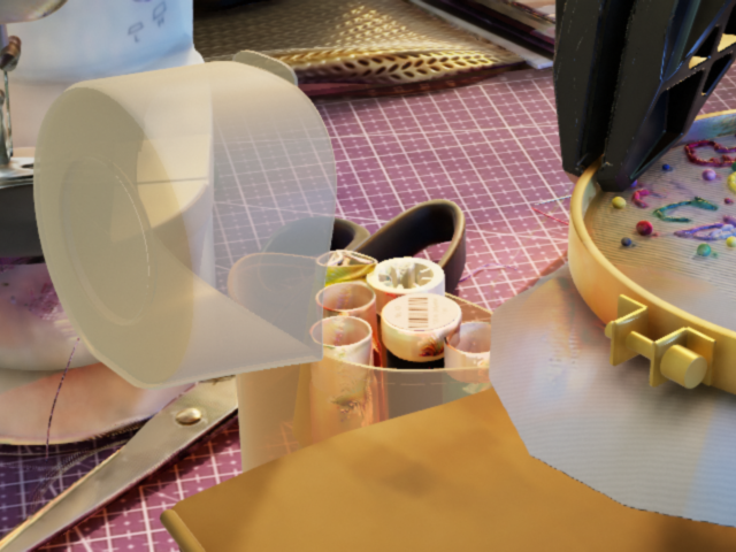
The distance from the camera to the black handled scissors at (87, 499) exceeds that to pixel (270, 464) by 9.9 cm.
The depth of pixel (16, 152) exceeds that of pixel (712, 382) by 22.2 cm.
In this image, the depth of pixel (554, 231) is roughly 59.1 cm.
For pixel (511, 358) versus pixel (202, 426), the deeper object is pixel (202, 426).
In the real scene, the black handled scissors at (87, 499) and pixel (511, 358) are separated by 18.3 cm, point to point.
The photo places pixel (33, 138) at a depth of 53.4 cm.
